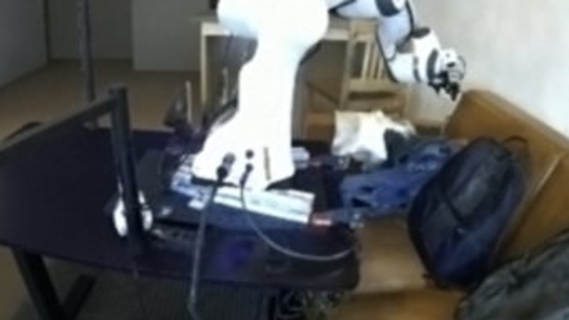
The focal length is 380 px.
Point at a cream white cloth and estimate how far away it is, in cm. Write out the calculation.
Pixel: (360, 133)
Edges: (374, 110), (374, 167)
Size in pixels = 167 - 110 = 57 px
Real size ≈ 20.6 cm
Depth = focal length × real size / size in pixels = 380 × 20.6 / 57 = 137.3 cm
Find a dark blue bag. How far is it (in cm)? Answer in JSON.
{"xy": [447, 215], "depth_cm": 96.5}
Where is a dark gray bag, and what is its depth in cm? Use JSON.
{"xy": [517, 312], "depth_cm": 62.8}
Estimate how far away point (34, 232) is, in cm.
63.6
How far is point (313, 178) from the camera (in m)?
0.89
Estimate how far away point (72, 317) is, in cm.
115.5
